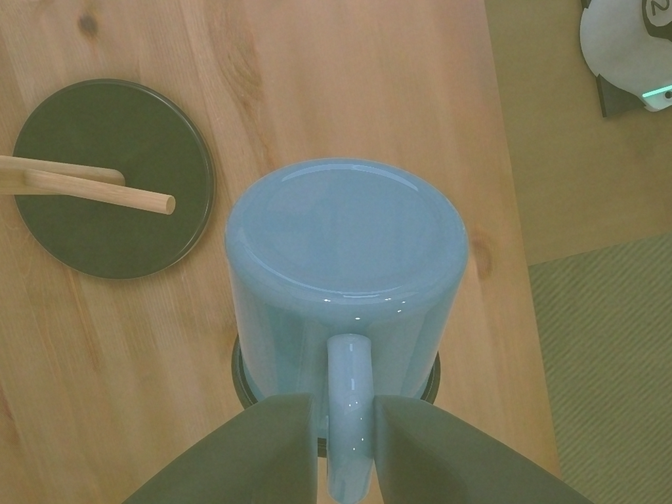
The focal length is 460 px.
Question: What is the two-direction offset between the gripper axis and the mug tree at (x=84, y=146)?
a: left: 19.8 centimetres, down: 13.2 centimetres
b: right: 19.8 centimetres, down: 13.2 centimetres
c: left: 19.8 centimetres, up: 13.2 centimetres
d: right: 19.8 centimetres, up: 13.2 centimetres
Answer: c

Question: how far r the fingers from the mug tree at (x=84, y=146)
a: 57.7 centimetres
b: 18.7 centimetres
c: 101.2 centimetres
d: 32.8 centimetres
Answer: d

